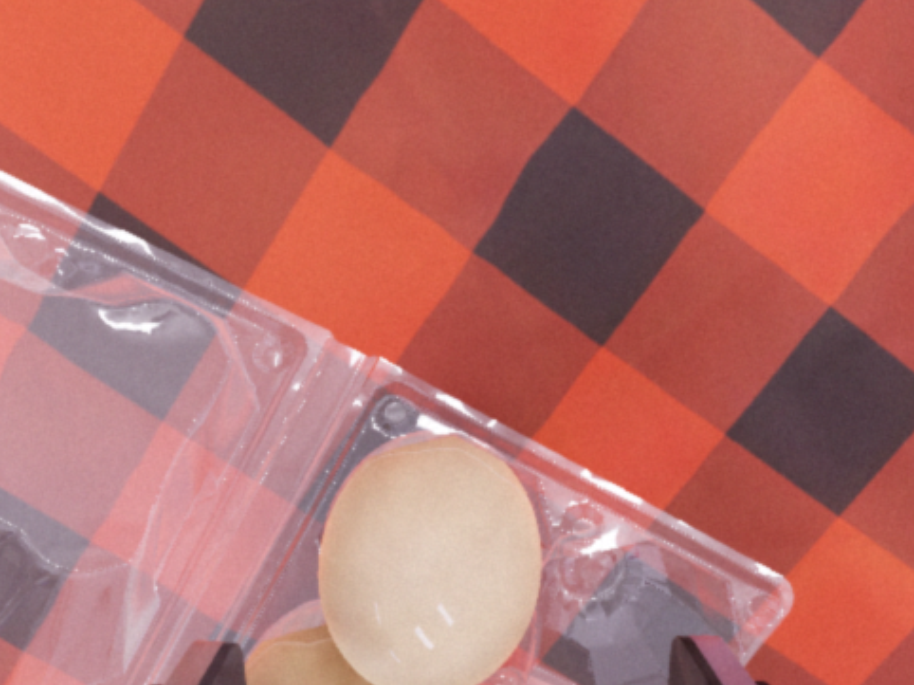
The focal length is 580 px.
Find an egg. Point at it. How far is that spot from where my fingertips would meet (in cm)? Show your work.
Where the fingertips would meet: pixel (458, 649), depth ≈ 10.3 cm
Egg: pixel (429, 630), depth ≈ 8.9 cm
Ahead = object depth − fingertip depth = 8.9 − 10.3 = -1.4 cm
Right of the fingertips ≈ -0.5 cm
Down from the fingertips ≈ -1.0 cm
Total distance = √(ahead² + right² + down²) = √((-1.4)² + (-0.5)² + (-1.0)²) = 1.8 cm
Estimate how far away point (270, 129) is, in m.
0.136
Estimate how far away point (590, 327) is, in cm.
14.6
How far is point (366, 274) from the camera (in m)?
0.143
